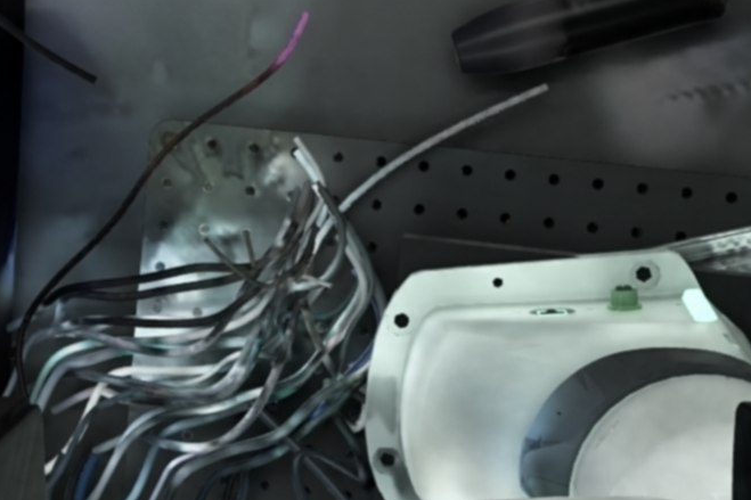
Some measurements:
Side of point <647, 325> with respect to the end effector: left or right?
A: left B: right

B

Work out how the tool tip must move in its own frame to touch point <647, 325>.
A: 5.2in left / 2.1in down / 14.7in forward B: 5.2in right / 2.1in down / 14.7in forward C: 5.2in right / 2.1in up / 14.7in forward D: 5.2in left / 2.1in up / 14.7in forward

B

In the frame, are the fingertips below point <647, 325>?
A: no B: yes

B

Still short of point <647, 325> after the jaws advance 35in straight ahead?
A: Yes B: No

B

